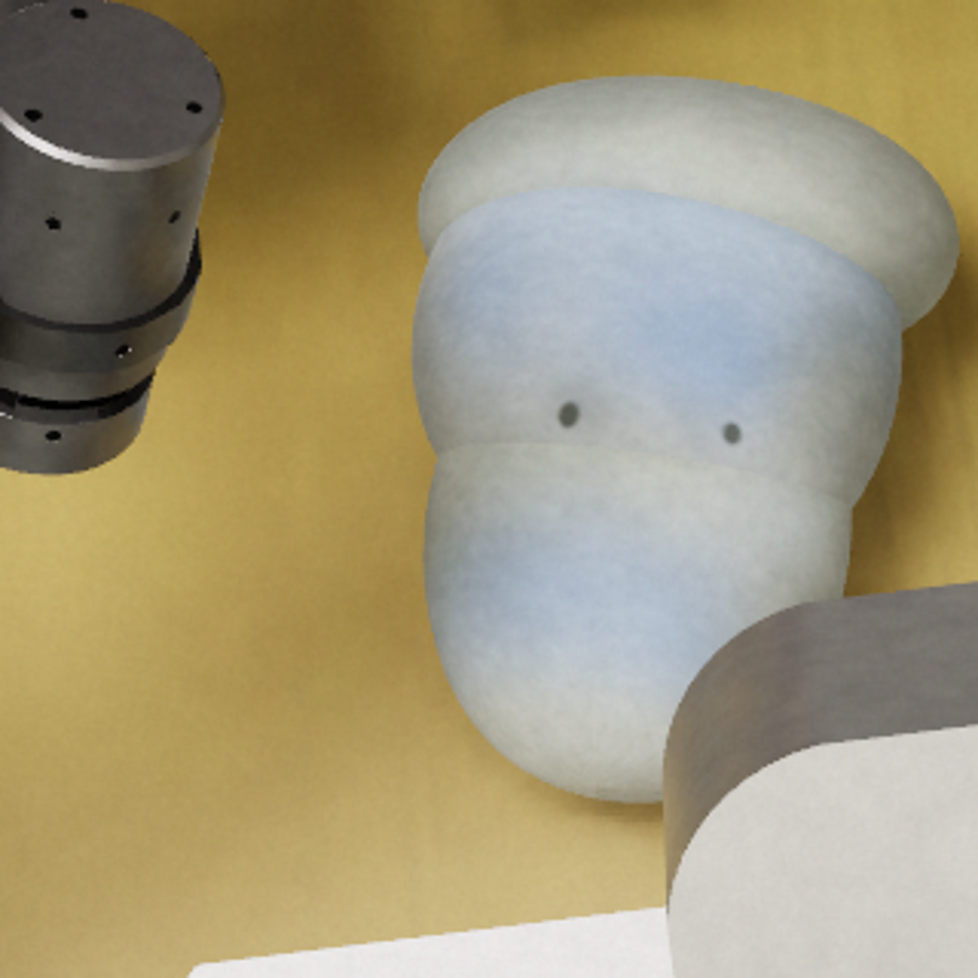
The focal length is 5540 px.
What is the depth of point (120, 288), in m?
1.191
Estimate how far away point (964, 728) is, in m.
0.526
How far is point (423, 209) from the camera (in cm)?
145.6
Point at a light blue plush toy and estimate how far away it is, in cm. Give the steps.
Pixel: (661, 359)
Endpoints: (507, 757), (738, 83)
Apparent span = √((738 - 507)² + (757 - 83)²) = 712 px
True span ≈ 18.2 cm
Depth = focal length × true span / apparent span = 5540 × 18.2 / 712 = 141.6 cm
